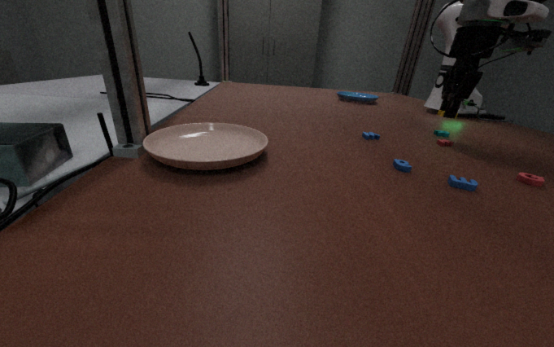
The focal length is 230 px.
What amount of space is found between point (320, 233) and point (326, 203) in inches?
2.31

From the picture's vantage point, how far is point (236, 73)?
7.133 ft

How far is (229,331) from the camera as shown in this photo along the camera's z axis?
15.0cm

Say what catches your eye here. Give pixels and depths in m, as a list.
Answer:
- blue plate [358, 98]: 1.034 m

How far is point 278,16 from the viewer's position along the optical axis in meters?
1.993

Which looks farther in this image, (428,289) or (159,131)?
(159,131)

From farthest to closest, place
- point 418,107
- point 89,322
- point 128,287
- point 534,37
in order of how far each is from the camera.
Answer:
1. point 418,107
2. point 534,37
3. point 128,287
4. point 89,322

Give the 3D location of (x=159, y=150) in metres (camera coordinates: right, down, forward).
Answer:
(-0.190, -0.039, 0.379)

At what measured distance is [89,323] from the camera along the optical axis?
0.149 metres

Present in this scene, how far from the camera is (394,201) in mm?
303

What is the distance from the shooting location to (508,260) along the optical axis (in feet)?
0.726

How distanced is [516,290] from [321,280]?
16.1 centimetres

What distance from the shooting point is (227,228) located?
9.29 inches

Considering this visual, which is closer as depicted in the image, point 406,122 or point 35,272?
point 35,272

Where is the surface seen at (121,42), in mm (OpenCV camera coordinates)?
(-213, -180, 316)

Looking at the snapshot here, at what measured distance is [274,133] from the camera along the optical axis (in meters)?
0.542

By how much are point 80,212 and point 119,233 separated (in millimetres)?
63

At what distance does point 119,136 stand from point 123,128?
0.016 meters
